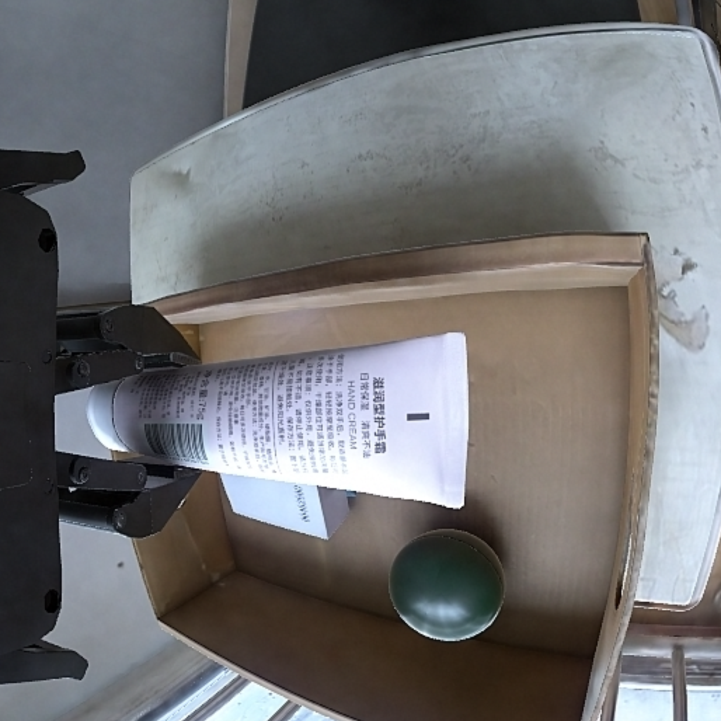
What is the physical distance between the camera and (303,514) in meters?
0.288

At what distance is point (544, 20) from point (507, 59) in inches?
10.73

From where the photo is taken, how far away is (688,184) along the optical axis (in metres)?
0.183

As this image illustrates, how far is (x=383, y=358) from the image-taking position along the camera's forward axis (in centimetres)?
12.4

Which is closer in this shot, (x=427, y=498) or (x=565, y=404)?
(x=427, y=498)

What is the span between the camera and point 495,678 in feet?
0.759

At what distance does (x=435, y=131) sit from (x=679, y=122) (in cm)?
15.0

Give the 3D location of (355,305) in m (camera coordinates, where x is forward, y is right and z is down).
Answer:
(0.297, -0.003, -0.037)

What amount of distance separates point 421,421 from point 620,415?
15.7cm

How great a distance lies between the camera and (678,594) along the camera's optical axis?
0.201 metres

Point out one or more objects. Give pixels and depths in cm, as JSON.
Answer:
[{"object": "pink cream tube", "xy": [361, 429], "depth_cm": 12.4}]

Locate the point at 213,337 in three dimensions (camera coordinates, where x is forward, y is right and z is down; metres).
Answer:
(0.374, -0.128, -0.021)

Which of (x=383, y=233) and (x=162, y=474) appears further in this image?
(x=383, y=233)

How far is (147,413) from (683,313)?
0.838 ft

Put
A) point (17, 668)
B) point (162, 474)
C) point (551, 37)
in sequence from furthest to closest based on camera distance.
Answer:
point (551, 37) → point (162, 474) → point (17, 668)

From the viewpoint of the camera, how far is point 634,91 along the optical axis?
0.188m

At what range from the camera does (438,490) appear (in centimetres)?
12.2

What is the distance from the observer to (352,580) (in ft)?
1.072
